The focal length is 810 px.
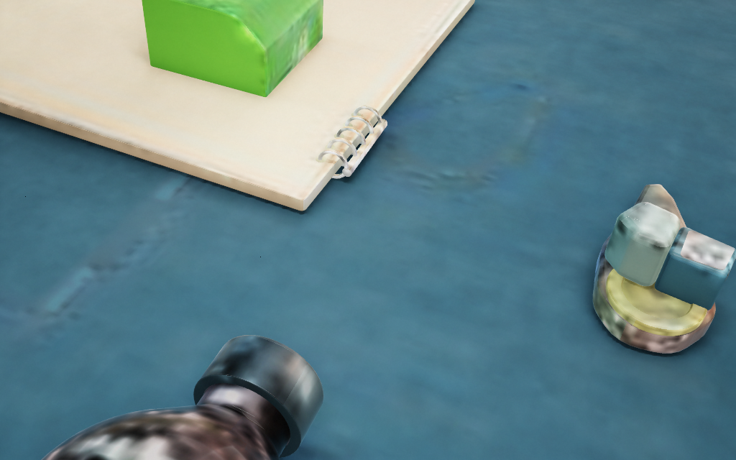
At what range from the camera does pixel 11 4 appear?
41.3 centimetres

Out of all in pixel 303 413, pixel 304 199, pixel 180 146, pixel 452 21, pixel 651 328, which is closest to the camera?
pixel 303 413

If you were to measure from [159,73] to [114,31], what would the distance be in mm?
48

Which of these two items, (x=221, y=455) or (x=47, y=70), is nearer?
(x=221, y=455)

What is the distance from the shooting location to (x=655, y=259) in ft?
0.88

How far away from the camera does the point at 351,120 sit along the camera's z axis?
34.7 centimetres

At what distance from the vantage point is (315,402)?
0.20 meters

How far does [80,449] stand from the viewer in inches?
6.29

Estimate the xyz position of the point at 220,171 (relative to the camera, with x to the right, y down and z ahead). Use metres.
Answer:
(-0.058, -0.023, 0.319)

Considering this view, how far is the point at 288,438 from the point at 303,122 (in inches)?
7.05

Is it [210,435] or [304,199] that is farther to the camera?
[304,199]

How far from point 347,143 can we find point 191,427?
182mm

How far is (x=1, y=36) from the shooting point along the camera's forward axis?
0.39 m

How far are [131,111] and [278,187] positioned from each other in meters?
0.08

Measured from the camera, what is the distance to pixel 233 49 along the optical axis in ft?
1.16

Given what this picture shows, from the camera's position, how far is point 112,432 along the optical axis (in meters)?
0.16

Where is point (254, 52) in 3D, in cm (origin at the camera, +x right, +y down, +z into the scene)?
(-4.9, -7.7, 34.9)

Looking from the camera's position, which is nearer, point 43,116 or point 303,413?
point 303,413

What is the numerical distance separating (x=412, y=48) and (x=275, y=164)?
0.392ft

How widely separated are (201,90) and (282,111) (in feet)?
0.13

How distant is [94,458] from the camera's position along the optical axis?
15.6cm

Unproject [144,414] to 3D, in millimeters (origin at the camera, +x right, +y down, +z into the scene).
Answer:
(-47, 39, 171)

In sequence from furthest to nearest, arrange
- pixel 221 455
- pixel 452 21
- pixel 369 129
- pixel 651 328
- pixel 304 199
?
pixel 452 21, pixel 369 129, pixel 304 199, pixel 651 328, pixel 221 455
